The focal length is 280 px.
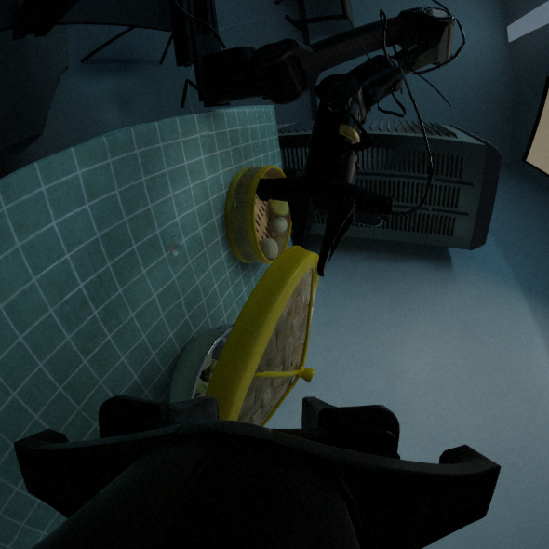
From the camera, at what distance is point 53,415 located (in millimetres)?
215

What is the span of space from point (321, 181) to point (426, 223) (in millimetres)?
803

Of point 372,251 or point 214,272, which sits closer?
point 214,272

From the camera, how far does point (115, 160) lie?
0.280 metres

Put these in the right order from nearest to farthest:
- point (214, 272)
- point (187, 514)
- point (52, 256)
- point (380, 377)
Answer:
1. point (187, 514)
2. point (52, 256)
3. point (214, 272)
4. point (380, 377)

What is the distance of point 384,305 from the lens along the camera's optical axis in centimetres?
83.5

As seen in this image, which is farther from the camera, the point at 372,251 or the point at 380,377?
the point at 372,251

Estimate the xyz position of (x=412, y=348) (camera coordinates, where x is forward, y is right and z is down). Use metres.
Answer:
(0.674, 0.378, 0.202)

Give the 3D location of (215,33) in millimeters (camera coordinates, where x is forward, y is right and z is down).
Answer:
(329, -101, -400)

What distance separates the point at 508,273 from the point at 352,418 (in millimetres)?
1226

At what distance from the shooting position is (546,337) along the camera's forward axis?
56.1 cm

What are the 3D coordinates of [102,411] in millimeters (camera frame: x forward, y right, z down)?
(67, -54, 42)

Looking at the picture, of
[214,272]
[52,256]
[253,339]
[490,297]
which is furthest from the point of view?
[490,297]

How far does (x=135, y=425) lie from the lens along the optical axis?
67 millimetres

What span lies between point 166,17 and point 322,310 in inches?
33.50

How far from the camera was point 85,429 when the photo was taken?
0.255m

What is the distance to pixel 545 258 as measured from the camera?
0.882 metres

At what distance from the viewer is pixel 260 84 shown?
1.186ft

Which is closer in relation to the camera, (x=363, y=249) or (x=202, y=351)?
(x=202, y=351)

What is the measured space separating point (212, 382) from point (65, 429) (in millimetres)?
256

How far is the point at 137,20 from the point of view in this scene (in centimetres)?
24.3

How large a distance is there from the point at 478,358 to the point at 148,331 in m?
0.789

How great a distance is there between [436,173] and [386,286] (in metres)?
0.430
